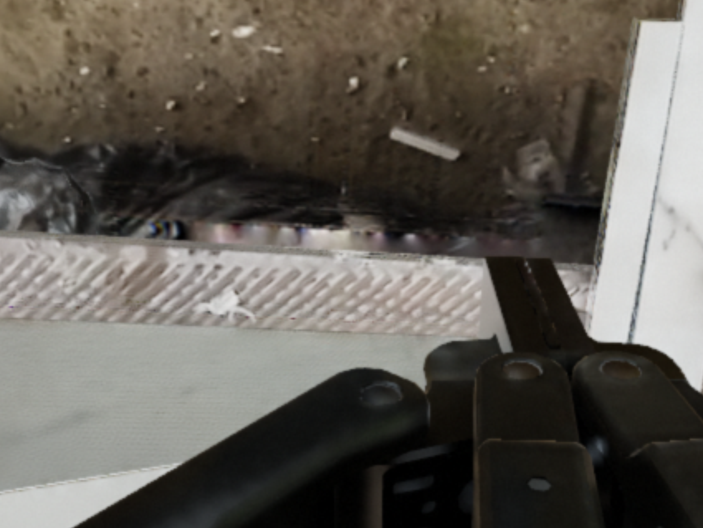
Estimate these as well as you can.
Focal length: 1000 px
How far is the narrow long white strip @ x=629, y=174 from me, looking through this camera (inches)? 17.7 inches.
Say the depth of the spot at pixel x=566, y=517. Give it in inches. The camera is 3.7 inches from the spot at pixel x=566, y=517.
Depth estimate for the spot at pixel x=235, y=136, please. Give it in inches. 54.1 inches or so.
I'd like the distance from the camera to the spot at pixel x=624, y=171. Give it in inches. About 17.7 inches.
